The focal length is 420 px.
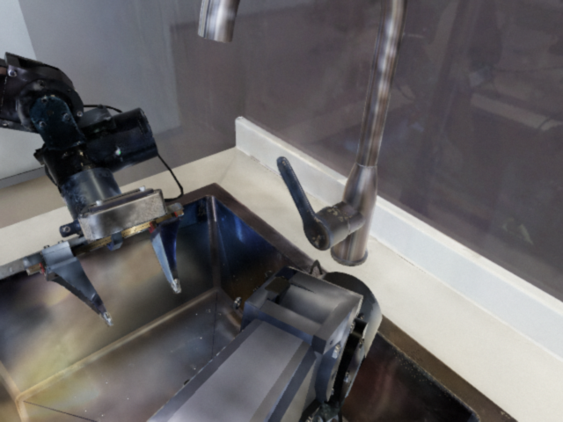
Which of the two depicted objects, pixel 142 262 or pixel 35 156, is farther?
pixel 142 262

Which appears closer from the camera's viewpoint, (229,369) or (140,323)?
(229,369)

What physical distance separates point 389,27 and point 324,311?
275 mm

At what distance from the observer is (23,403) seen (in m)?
0.582

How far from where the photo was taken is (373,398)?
502 mm

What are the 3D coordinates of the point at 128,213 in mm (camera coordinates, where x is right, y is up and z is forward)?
(-138, -2, 376)

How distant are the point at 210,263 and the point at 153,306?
0.116 m

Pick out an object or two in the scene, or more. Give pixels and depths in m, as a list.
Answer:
- faucet handle [327,225]: 0.451 m

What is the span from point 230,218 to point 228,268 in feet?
0.385

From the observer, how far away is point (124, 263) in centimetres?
59.6

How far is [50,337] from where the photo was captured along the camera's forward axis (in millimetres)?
574

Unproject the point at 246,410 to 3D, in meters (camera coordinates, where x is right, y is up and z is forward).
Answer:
(-0.013, -0.073, 0.153)

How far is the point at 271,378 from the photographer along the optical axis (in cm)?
16.8

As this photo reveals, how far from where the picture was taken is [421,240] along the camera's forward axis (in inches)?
20.25

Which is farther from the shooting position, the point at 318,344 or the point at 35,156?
the point at 35,156

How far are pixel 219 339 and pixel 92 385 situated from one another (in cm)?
19.4

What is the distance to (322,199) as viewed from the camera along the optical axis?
0.635 metres

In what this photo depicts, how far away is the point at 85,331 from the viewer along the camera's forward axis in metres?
0.610
